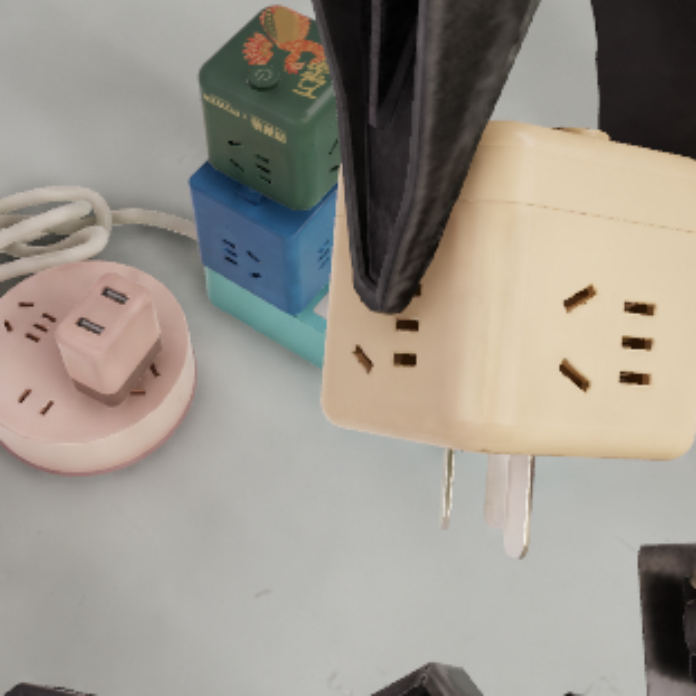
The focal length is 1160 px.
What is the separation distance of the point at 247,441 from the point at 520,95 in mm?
267

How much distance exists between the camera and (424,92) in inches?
7.35

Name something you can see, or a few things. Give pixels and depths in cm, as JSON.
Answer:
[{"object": "turquoise long power strip", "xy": [312, 323], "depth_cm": 53.8}, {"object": "yellow plug adapter", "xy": [594, 267], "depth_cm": 20.7}, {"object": "pink round power strip", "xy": [57, 412], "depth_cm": 51.3}, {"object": "blue cube plug adapter", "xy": [245, 220], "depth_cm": 50.0}]

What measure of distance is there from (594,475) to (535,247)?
1.144 feet

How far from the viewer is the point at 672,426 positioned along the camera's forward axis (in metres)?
0.218

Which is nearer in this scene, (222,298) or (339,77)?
(339,77)

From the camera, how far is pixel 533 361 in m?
0.201

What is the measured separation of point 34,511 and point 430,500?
17.8 cm

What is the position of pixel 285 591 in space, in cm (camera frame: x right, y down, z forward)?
(-2.7, 10.4, 50.1)

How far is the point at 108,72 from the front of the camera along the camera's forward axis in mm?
672

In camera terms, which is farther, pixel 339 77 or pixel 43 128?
pixel 43 128

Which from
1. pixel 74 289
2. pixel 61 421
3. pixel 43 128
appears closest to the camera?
pixel 61 421

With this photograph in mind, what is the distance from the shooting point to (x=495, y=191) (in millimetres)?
199

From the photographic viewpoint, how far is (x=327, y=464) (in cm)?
53.4

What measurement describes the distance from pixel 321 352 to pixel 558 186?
0.351m

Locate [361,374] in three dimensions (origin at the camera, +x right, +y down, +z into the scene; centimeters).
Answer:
(0.2, 0.5, 22.5)

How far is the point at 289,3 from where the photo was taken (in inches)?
27.75

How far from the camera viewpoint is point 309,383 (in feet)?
1.827
